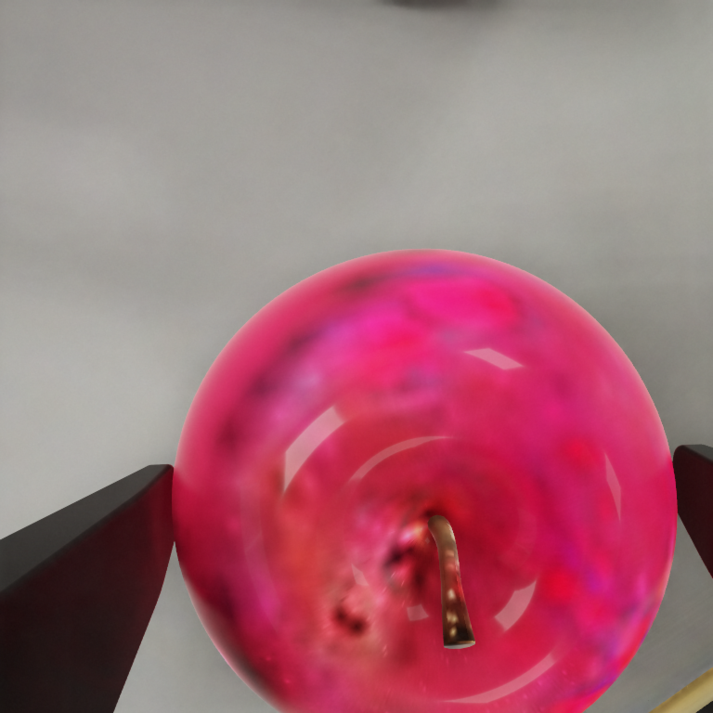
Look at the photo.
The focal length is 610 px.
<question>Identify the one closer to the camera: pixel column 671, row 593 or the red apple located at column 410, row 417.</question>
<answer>red apple located at column 410, row 417</answer>
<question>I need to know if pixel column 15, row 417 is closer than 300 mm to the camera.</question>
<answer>yes</answer>
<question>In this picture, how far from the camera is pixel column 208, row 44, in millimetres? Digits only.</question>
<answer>142</answer>
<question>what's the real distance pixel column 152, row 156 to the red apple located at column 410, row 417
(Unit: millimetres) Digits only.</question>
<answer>102</answer>
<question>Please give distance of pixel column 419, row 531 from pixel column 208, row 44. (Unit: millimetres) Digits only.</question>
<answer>120</answer>
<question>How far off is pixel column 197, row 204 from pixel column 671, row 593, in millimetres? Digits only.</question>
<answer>150</answer>
